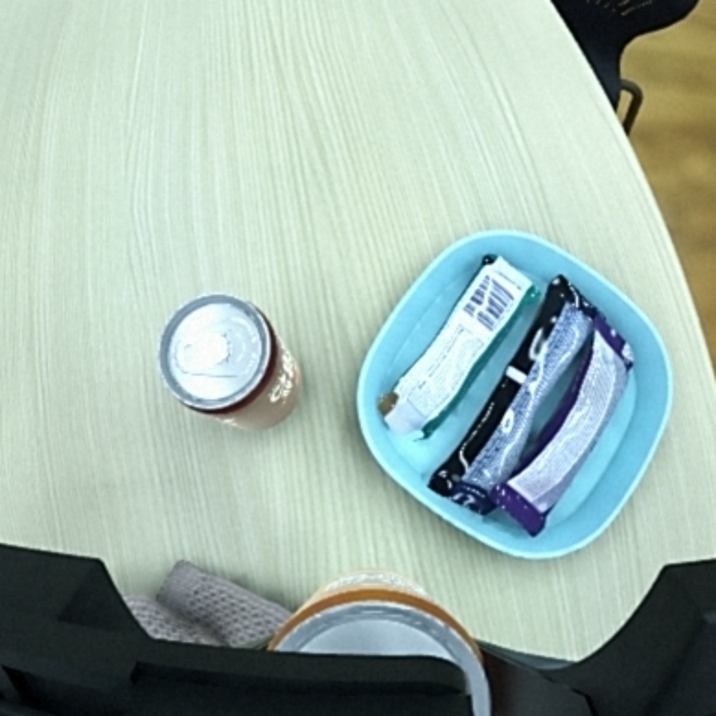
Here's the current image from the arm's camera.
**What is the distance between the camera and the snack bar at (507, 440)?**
29.8 cm

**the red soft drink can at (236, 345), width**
5.5 cm

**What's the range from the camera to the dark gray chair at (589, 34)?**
66.5 cm

